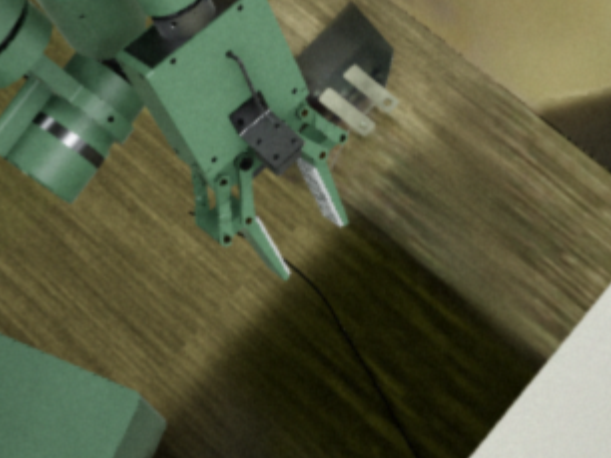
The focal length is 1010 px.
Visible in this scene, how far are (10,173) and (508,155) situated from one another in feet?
3.03

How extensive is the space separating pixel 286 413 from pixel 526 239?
53.3 cm

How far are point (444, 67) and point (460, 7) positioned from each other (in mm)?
487

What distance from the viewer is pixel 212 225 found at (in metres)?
0.71

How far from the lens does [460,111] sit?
1.92 metres

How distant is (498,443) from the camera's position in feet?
2.87

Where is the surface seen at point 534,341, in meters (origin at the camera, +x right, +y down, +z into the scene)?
(0.402, 0.197, 1.776)

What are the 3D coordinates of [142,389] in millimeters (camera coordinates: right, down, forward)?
(-278, 273, 1759)

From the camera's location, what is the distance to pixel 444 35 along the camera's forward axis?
157.4 cm

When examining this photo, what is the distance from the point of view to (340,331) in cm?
178.6

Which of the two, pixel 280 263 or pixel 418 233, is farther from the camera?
pixel 418 233

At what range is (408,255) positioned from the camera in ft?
6.00

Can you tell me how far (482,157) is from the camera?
188.6cm

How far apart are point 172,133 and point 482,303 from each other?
48.56 inches

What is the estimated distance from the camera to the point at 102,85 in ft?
2.56

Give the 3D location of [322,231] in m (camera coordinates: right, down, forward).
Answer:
(0.031, 0.003, 1.844)

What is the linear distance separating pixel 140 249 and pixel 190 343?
197 mm

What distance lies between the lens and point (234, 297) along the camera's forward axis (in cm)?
180.7

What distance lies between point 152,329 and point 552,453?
103.7 cm

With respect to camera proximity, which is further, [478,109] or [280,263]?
[478,109]
